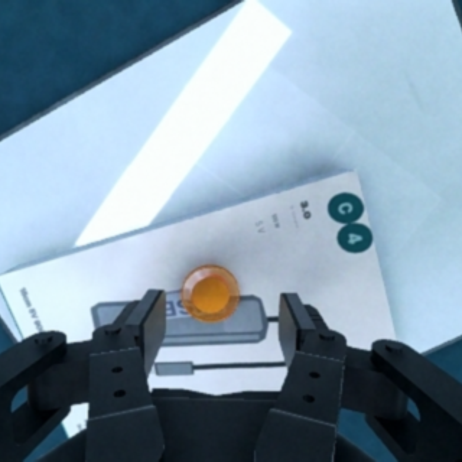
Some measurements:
(1) Left or right: where is the spot at pixel column 96, row 9 relative to the jaws?
Solution: left
(2) Break down the path from the hand to the spot at pixel column 214, row 391 into its three gripper-frame parts. Measure in cm.
Solution: left: 0.5 centimeters, then down: 5.9 centimeters, then forward: 3.2 centimeters
(3) What is the distance between the camera and the spot at pixel column 96, row 9, in cm?
Solution: about 18.3 centimeters
